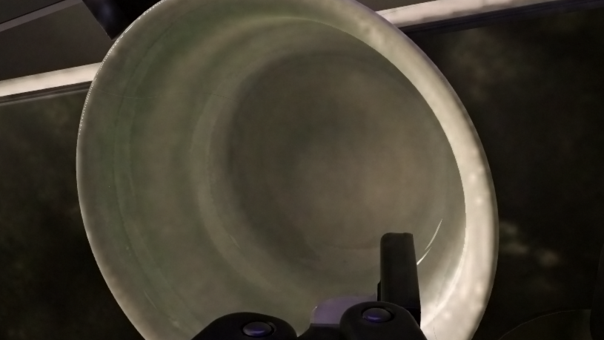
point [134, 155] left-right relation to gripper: left
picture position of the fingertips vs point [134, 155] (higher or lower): lower
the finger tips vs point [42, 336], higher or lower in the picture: higher
